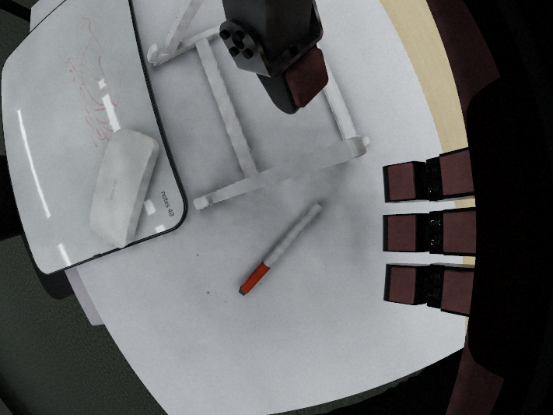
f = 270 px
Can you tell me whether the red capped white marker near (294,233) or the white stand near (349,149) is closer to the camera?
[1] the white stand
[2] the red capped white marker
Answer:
1
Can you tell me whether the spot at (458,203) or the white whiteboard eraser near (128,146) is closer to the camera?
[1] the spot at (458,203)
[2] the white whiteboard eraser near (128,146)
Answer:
2
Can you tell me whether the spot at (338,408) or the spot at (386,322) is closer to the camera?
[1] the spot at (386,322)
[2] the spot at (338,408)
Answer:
1
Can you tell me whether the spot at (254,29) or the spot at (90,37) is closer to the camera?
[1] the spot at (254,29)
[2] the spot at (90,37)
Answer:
1
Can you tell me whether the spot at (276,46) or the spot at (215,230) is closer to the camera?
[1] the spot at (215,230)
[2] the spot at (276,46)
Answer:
2
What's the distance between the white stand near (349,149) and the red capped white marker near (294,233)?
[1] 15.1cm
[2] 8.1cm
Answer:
1
